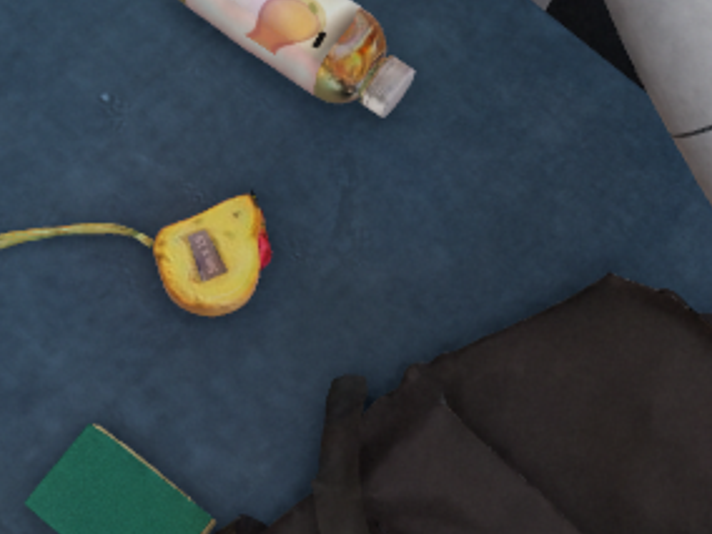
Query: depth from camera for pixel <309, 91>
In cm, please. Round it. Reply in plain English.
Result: I'd say 73 centimetres.
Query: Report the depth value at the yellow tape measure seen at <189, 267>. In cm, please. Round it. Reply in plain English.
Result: Roughly 67 centimetres from the viewpoint.
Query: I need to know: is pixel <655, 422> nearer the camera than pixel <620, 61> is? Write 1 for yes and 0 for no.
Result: 1
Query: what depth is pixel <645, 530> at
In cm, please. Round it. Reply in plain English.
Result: Close to 66 centimetres.
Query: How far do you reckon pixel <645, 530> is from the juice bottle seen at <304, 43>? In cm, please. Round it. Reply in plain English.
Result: Best guess: 38 centimetres.
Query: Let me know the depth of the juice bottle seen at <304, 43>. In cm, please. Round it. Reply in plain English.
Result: About 70 centimetres.
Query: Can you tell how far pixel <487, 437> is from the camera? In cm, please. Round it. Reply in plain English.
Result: Pixel <487, 437> sits about 67 centimetres away.
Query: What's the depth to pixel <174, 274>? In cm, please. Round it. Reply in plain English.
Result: About 67 centimetres from the camera.
